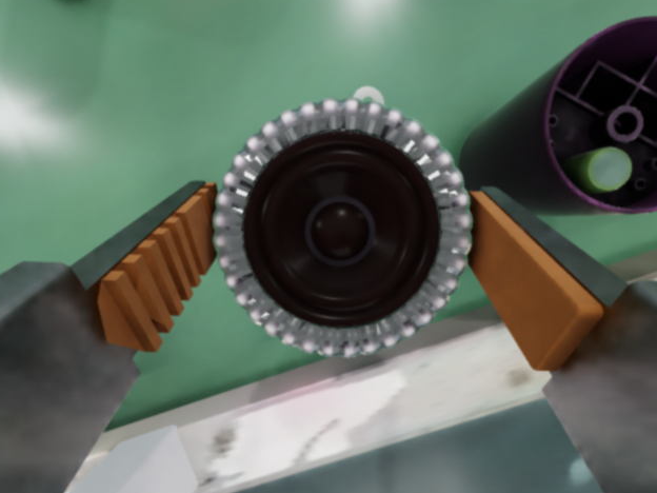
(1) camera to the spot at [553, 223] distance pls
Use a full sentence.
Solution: The spot at [553, 223] is at a depth of 16.4 cm.
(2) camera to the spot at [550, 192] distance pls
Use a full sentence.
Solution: The spot at [550, 192] is at a depth of 10.0 cm.
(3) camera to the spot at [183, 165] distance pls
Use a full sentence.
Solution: The spot at [183, 165] is at a depth of 17.2 cm.
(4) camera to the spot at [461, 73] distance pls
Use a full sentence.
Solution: The spot at [461, 73] is at a depth of 16.0 cm.
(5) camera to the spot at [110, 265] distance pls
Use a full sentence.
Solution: The spot at [110, 265] is at a depth of 4.1 cm.
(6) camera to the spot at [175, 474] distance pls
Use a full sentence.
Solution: The spot at [175, 474] is at a depth of 14.7 cm.
